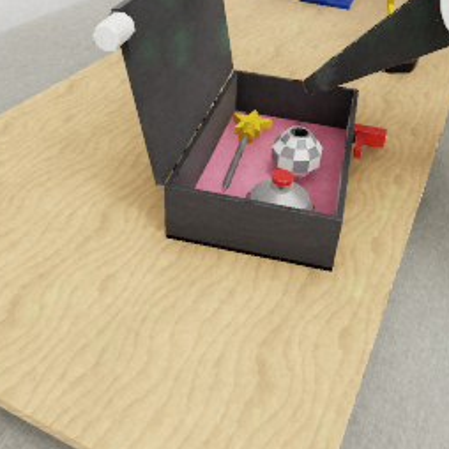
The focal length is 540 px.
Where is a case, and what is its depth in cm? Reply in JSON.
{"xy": [186, 46], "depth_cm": 28.1}
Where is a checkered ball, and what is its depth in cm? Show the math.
Position in the image: (303, 147)
Edges: (282, 134), (311, 171)
Apparent span = √((311 − 282)² + (171 − 134)²) = 47 px
Real span ≈ 2.6 cm
Distance = focal length × real span ÷ apparent span = 540 × 2.6 ÷ 47 = 29.9 cm
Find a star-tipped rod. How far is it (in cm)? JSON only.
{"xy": [246, 133], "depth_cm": 34.0}
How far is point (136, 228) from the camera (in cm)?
27.7
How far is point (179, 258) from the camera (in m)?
0.262
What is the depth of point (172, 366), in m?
0.213
